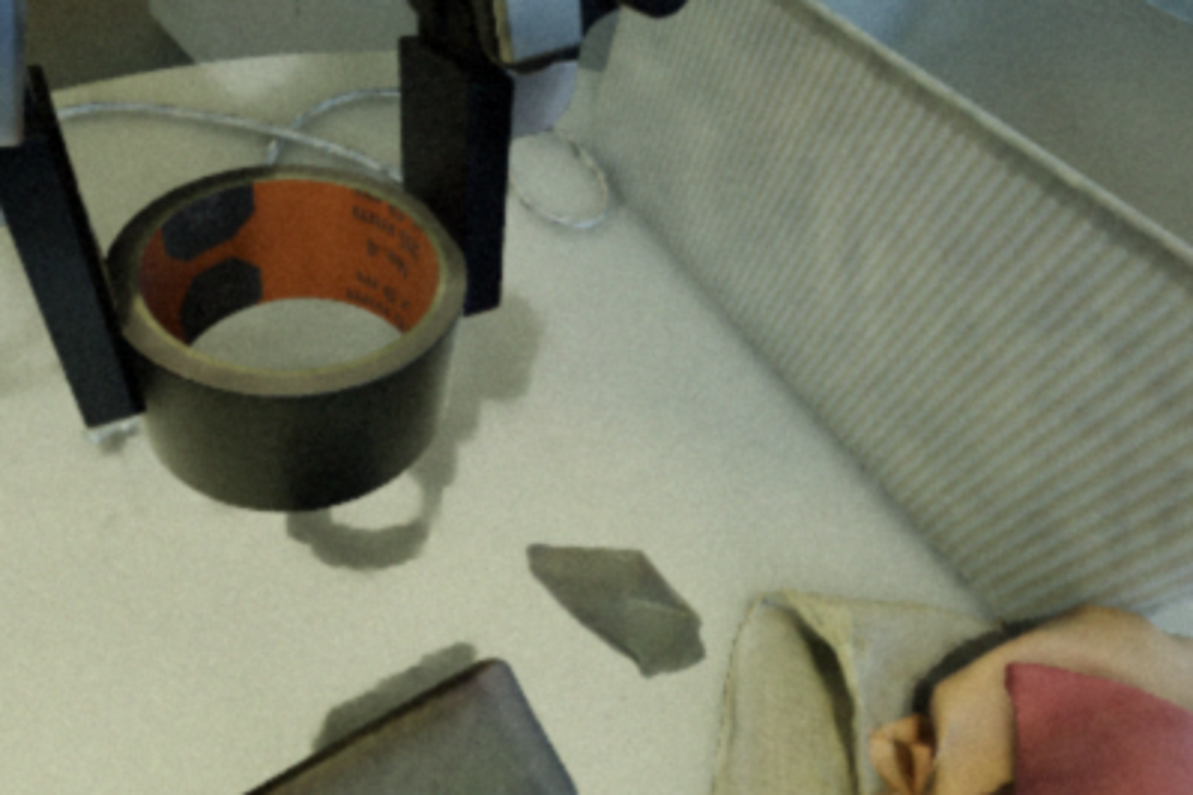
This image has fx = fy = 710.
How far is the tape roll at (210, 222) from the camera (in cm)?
10.4
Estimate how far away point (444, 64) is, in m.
0.093
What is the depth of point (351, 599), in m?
0.244
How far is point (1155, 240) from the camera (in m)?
0.209
